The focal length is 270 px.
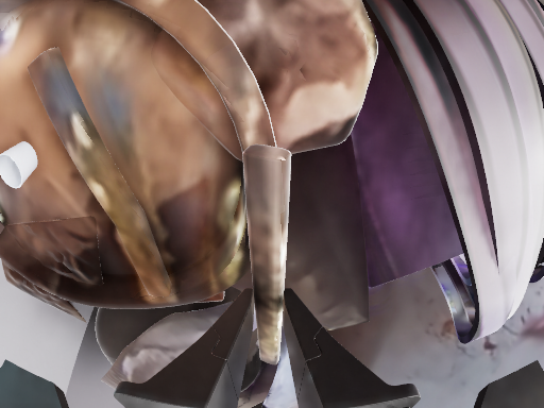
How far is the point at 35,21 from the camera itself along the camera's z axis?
70 mm

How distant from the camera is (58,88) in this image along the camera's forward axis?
8.3 cm

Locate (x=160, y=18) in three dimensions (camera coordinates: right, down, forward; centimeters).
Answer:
(-3.4, -5.7, 6.5)

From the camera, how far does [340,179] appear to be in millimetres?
186

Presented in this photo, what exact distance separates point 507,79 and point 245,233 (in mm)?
157

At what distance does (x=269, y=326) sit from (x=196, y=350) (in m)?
0.07

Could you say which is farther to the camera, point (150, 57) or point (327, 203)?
point (327, 203)

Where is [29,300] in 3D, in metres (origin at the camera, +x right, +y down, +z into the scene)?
(-1.023, 0.405, 0.775)

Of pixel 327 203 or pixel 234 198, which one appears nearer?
pixel 234 198

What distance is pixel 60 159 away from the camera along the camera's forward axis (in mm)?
113

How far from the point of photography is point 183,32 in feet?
0.23

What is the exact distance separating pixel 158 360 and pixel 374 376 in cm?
41.4

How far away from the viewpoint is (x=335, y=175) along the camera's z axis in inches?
7.31

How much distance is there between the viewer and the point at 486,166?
0.10 m

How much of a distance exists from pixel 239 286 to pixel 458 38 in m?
0.26

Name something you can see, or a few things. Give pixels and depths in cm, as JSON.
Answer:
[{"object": "small white hollow cylinder", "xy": [18, 172], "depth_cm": 10.9}]

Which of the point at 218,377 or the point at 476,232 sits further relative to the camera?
the point at 476,232

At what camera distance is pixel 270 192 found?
8.3cm
